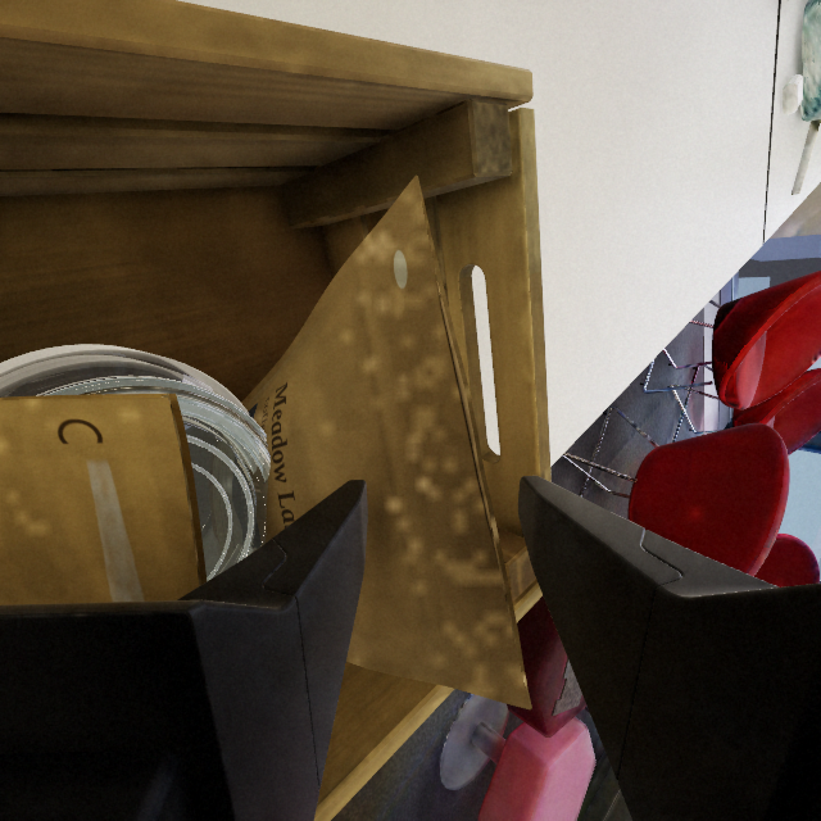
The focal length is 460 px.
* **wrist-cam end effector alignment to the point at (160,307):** 11.9 centimeters to the left; 3.3 centimeters up
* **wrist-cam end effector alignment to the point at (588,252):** 18.1 centimeters to the right; 5.7 centimeters up
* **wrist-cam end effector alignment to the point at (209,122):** 6.6 centimeters to the left; 9.3 centimeters up
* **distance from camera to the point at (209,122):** 13.5 centimeters
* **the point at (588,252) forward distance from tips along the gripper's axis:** 39.2 centimeters
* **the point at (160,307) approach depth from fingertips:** 11.4 centimeters
